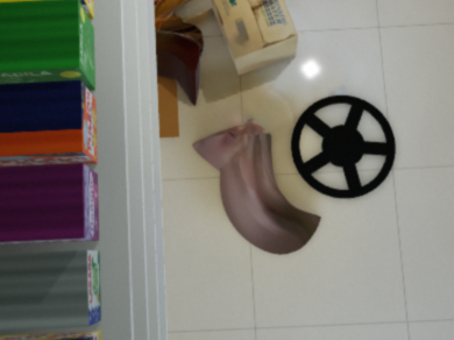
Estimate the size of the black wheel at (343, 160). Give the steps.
Real size ≈ 41.5 cm
Endpoints: (343, 95), (343, 199)
Apparent size = 199 − 95 = 104 px
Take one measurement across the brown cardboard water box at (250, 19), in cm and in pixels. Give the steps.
Real size ≈ 25.8 cm
Endpoints: (221, 30), (286, 6)
Apparent size = √((286 − 221)² + (30 − 6)²) = 69 px
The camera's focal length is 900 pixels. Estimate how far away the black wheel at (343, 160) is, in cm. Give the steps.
Depth = focal length × real size / apparent size = 900 × 41.5 / 104 = 359.1 cm
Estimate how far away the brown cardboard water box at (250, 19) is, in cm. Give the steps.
Depth = focal length × real size / apparent size = 900 × 25.8 / 69 = 336.5 cm
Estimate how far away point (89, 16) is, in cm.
184.5
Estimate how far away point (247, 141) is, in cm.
355.5
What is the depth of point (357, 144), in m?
3.60
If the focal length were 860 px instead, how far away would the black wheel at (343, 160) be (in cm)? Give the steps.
Depth = focal length × real size / apparent size = 860 × 41.5 / 104 = 343.2 cm
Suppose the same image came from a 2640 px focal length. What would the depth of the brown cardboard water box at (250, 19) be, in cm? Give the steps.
Depth = focal length × real size / apparent size = 2640 × 25.8 / 69 = 987.1 cm
